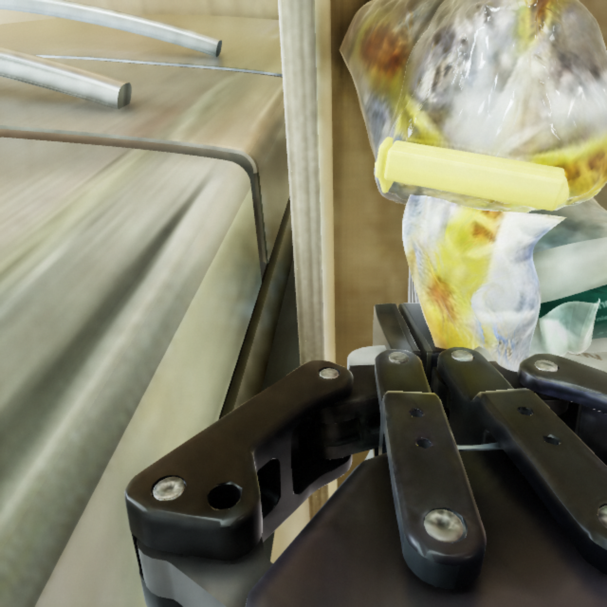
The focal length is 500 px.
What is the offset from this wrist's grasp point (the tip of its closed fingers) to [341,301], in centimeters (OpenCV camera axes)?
(-0.9, -1.0, 12.6)

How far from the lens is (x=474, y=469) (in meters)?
0.090

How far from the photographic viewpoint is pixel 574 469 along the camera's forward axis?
80mm

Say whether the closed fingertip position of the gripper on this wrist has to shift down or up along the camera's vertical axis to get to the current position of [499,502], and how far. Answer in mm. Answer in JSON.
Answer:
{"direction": "down", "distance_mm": 24}

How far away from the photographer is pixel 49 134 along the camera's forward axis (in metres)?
0.272

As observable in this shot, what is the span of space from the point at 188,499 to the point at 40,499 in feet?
0.103

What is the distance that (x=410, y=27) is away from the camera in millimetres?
181

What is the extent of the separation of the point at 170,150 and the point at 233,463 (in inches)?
8.70

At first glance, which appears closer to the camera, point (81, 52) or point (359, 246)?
point (359, 246)

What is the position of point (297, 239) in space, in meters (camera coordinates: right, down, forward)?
(-0.002, -0.023, 0.179)

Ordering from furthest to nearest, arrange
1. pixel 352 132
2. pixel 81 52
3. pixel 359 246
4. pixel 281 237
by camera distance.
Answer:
pixel 81 52 > pixel 281 237 > pixel 359 246 > pixel 352 132

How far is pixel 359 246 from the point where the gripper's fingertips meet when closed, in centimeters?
11.3

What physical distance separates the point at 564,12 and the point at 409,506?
0.147 meters

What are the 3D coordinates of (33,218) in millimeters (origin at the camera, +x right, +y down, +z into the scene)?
(-96, -30, 177)

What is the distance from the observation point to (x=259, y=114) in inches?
13.10

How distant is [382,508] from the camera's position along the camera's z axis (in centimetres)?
8.2

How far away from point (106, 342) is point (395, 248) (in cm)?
18.4

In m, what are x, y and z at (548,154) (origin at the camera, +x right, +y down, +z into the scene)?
(0.072, -0.044, 0.147)

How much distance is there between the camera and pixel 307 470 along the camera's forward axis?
119 millimetres

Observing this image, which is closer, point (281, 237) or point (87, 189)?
point (87, 189)

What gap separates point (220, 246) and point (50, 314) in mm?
79

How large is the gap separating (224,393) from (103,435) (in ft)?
0.322

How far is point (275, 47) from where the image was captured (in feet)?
2.008

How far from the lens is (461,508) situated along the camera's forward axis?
71 millimetres

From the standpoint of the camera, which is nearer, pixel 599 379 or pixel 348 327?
pixel 599 379

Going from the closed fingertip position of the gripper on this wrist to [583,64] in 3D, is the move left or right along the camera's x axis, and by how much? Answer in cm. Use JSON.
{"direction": "right", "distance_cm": 5.0}

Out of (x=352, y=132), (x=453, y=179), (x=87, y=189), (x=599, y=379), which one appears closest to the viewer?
(x=599, y=379)
